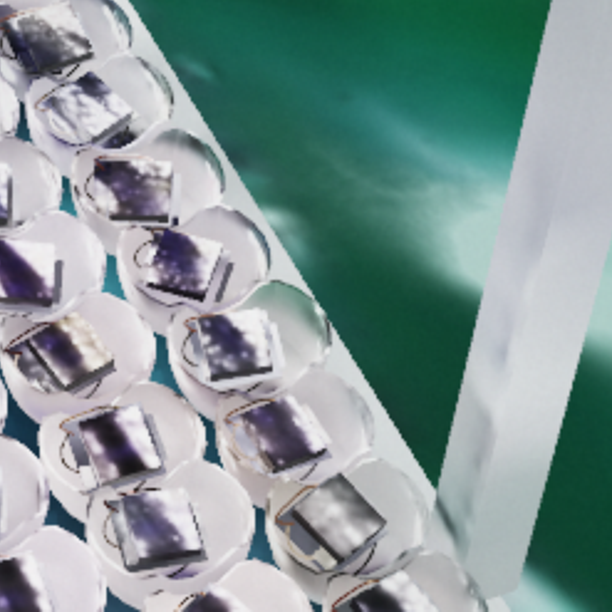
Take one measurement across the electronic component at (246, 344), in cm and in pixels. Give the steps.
Physical span ≈ 9.4 cm
Edges: (173, 374), (324, 313)
Span in the image = √((324 - 173)² + (374 - 313)²) = 163 px
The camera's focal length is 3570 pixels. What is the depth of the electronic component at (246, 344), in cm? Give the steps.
Distance from the camera = focal length × physical span / span in the image = 3570 × 9.4 / 163 = 205.9 cm
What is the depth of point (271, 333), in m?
2.014
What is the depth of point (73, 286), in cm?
207.8
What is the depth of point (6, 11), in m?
2.198
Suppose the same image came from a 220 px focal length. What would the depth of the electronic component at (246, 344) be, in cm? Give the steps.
Distance from the camera = focal length × physical span / span in the image = 220 × 9.4 / 163 = 12.7 cm
